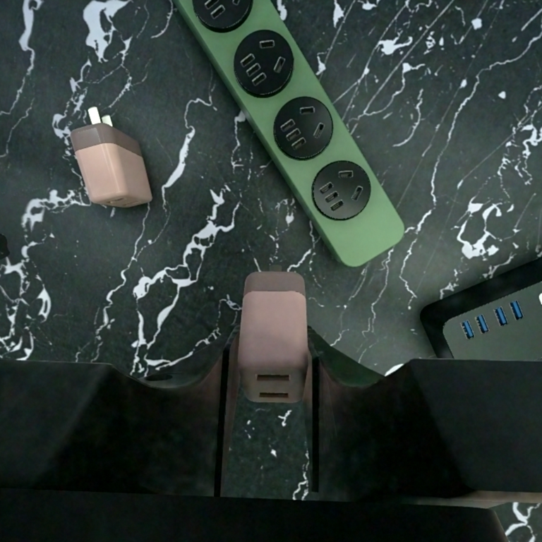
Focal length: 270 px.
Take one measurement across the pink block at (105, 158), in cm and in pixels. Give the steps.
Actual size ≈ 4.5 cm
Endpoints: (79, 168), (140, 147)
Size in pixels = √((140 − 79)² + (168 − 147)²) = 65 px
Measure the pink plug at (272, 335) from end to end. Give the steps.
Actual size ≈ 6.5 cm
Endpoints: (271, 402), (275, 264)
Size in pixels = √((275 − 271)² + (402 − 264)²) = 138 px
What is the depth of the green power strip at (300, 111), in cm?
16.5
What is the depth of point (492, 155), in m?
0.189
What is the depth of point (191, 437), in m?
0.065
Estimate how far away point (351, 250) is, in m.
0.177
